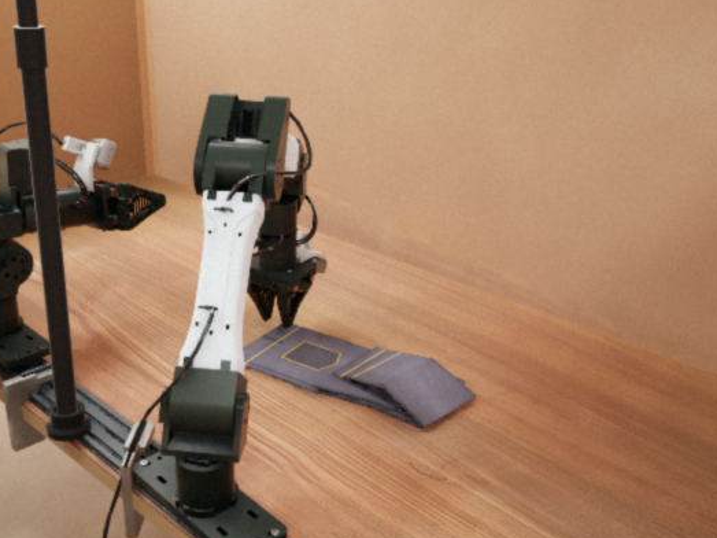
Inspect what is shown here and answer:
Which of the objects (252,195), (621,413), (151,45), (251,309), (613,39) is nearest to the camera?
(252,195)

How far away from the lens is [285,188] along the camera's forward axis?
122.6 cm

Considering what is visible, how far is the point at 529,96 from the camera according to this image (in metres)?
1.363

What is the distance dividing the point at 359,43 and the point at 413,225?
33.6 centimetres

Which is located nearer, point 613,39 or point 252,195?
point 252,195

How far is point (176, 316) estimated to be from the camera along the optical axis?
1.390 m

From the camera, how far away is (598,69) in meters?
1.277

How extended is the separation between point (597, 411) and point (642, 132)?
0.399 m

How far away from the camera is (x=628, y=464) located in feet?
3.500

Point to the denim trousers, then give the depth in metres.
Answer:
(422, 393), 1.160 metres

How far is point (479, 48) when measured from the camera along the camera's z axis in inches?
55.11

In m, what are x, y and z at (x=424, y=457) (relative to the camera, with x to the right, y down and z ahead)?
(0.080, 0.229, 1.062)

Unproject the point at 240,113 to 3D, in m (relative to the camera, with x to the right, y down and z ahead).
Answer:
(-0.136, -0.180, 1.013)

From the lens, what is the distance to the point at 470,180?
147.8cm

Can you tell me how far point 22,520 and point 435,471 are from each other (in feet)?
4.490

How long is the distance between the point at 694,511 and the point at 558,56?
26.48 inches

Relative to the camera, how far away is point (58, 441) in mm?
1085

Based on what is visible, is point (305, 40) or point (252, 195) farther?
point (305, 40)
